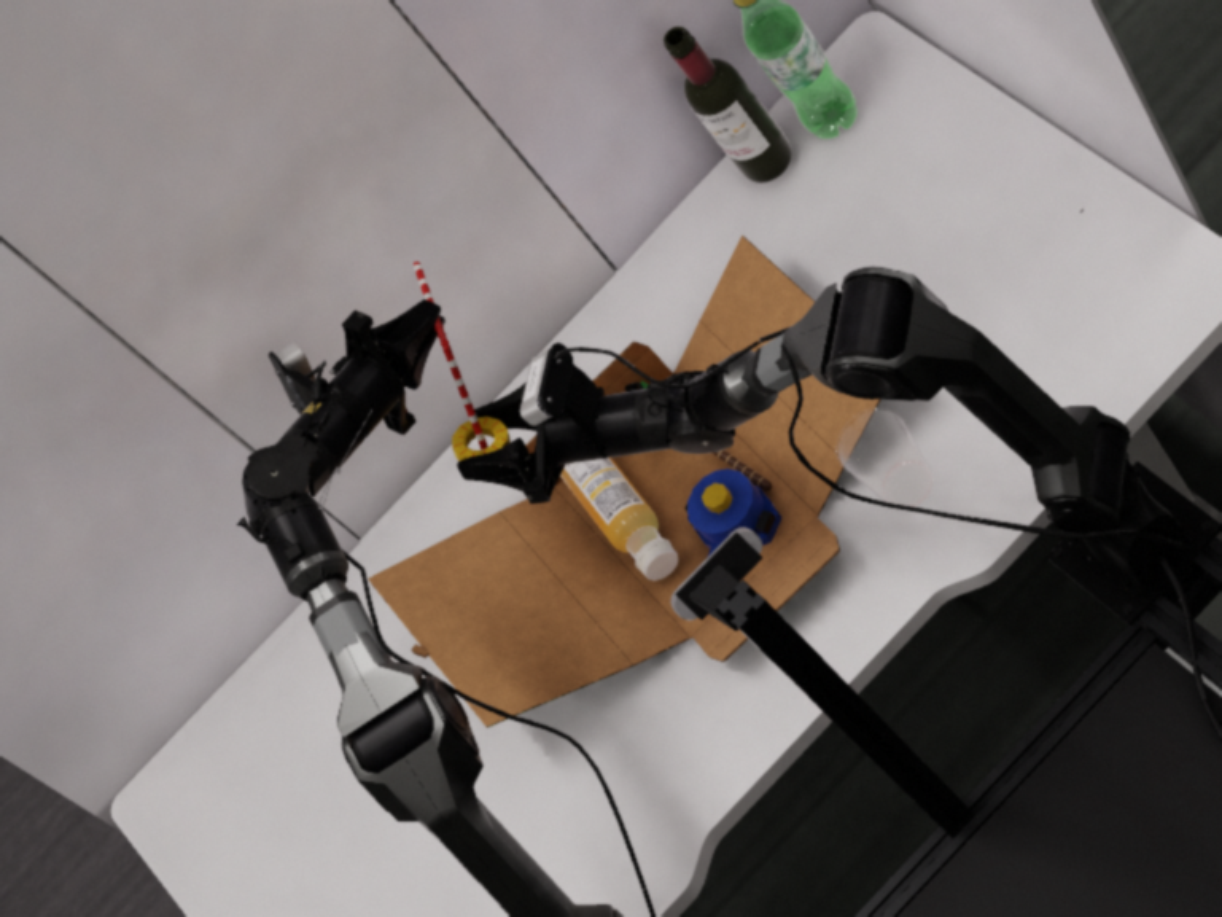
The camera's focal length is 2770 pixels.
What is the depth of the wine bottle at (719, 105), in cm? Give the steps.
True span ≈ 6.0 cm
Edge pixels: (700, 120), (747, 86)
Span in the image = √((747 − 700)² + (120 − 86)²) = 58 px
Distance from the camera = focal length × true span ÷ span in the image = 2770 × 6.0 ÷ 58 = 286.6 cm
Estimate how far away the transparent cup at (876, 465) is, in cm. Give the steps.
True span ≈ 6.8 cm
Edge pixels: (855, 477), (916, 445)
Span in the image = √((916 − 855)² + (477 − 445)²) = 69 px
Distance from the camera = focal length × true span ÷ span in the image = 2770 × 6.8 ÷ 69 = 273.0 cm
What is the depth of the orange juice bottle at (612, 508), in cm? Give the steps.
True span ≈ 5.2 cm
Edge pixels: (595, 522), (636, 490)
Span in the image = √((636 − 595)² + (522 − 490)²) = 52 px
Distance from the camera = focal length × true span ÷ span in the image = 2770 × 5.2 ÷ 52 = 277.0 cm
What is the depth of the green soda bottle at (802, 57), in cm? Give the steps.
True span ≈ 5.9 cm
Edge pixels: (771, 79), (819, 46)
Span in the image = √((819 − 771)² + (79 − 46)²) = 58 px
Distance from the camera = focal length × true span ÷ span in the image = 2770 × 5.9 ÷ 58 = 281.8 cm
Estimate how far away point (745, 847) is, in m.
3.467
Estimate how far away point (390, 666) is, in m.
2.325
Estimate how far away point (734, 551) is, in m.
2.198
